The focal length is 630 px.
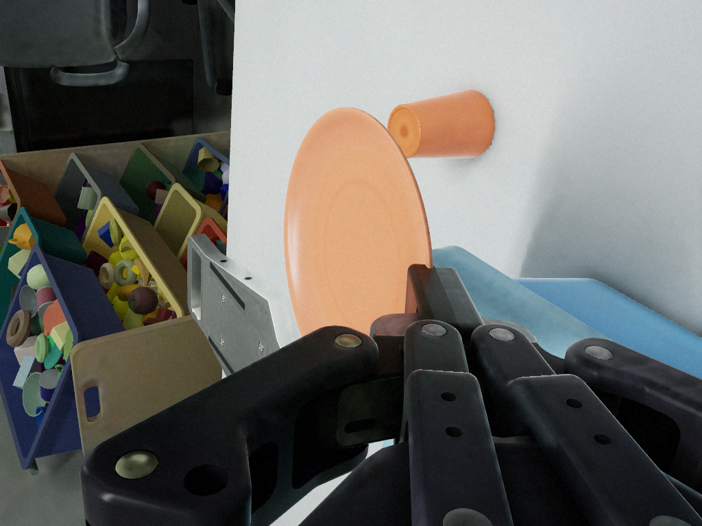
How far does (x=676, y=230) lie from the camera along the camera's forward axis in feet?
0.95

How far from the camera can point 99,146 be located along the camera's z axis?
6.040ft

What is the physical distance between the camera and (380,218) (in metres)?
0.20

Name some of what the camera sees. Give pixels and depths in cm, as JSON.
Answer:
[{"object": "orange toy tumbler", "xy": [451, 135], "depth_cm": 35.3}]

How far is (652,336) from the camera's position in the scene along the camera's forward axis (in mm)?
274

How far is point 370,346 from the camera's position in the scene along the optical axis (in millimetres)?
120

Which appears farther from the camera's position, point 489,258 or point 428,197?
point 428,197

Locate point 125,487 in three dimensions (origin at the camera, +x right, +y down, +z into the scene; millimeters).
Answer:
(-29, 29, 81)

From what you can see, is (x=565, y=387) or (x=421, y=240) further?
(x=421, y=240)

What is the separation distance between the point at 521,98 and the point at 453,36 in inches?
2.57

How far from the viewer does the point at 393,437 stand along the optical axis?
0.13 meters

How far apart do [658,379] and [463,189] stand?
293 millimetres

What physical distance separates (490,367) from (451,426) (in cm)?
3.0

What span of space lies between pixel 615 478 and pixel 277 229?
56.1 cm

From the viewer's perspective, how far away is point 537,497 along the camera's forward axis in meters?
0.09

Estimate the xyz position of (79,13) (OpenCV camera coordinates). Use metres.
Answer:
(-0.716, -0.660, 1.651)

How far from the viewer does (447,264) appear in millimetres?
279

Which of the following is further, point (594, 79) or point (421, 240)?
point (594, 79)
